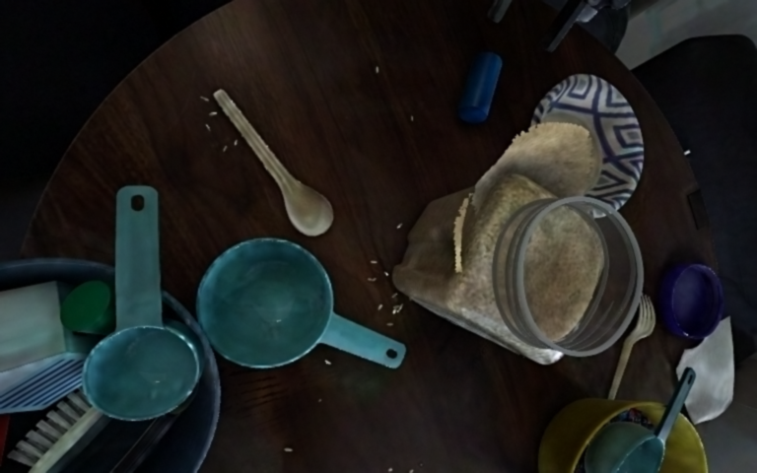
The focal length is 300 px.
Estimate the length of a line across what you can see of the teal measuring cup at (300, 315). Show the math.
Actual size ~ 8.1 cm
Opposite edges: (300, 356), (301, 247)
Size in the image = sqrt((301 - 300)**2 + (356 - 247)**2) = 109 px
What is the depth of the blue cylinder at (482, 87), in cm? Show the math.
Actual size ~ 2.8 cm
Opposite edges: (466, 83), (493, 91)
Size in the image = sqrt((493 - 466)**2 + (91 - 83)**2) = 28 px
Depth = focal length * actual size / size in the image = 300 * 2.8 / 28 = 30.0 cm
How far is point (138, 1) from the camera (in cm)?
118.2
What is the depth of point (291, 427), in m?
0.27
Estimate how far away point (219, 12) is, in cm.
26.0
